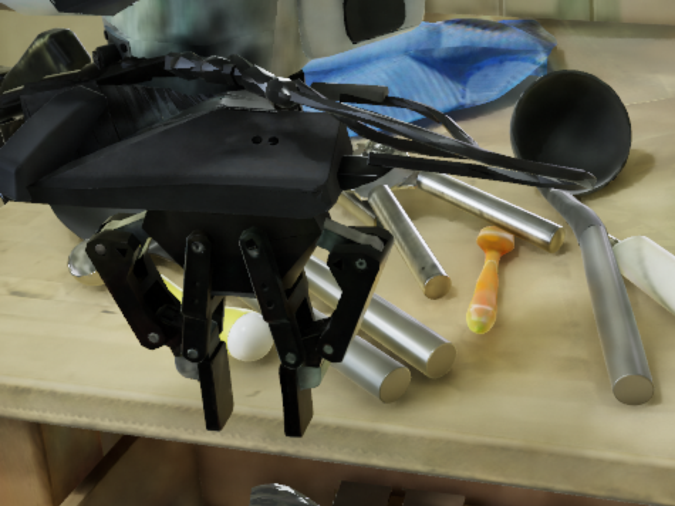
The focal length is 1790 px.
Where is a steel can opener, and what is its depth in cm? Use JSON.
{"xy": [370, 208], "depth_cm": 112.8}
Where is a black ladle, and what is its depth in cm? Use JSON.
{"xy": [556, 124], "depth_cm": 119.6}
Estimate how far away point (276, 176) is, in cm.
66.1
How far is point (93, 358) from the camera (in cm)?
100.4
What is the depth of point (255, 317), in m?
0.982
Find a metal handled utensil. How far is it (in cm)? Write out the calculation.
Pixel: (391, 377)
Edges: (361, 387), (385, 353)
Size in the image = √((385 − 361)² + (387 − 353)²) = 42 px
Physical size ≈ 2.2 cm
Depth = focal length × physical size / size in the image = 1790 × 2.2 / 42 = 93.8 cm
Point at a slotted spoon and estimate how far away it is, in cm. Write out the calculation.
Pixel: (412, 346)
Edges: (396, 354), (418, 321)
Size in the image = √((418 − 396)² + (354 − 321)²) = 40 px
Physical size ≈ 2.2 cm
Depth = focal length × physical size / size in the image = 1790 × 2.2 / 40 = 98.5 cm
